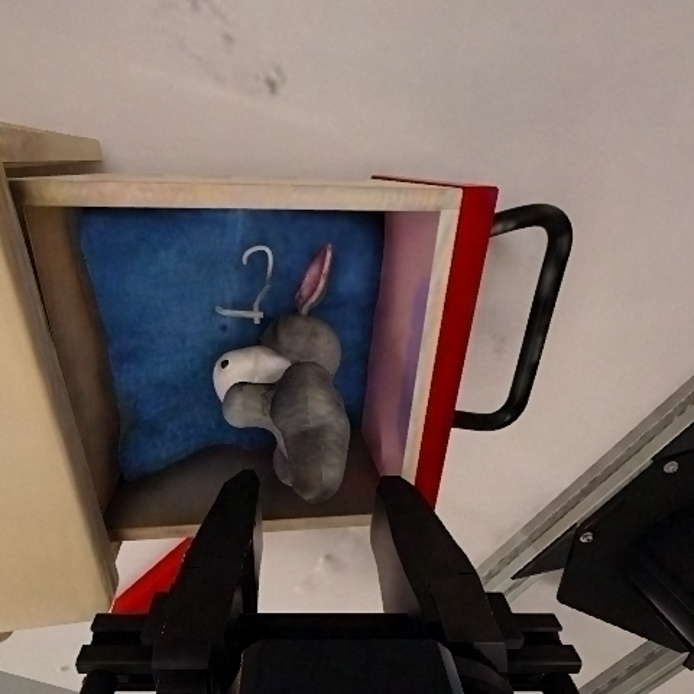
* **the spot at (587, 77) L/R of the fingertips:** right
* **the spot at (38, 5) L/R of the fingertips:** left
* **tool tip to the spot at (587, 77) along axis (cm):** 11.2
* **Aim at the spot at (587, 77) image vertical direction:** up
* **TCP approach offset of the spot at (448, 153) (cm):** 10.7
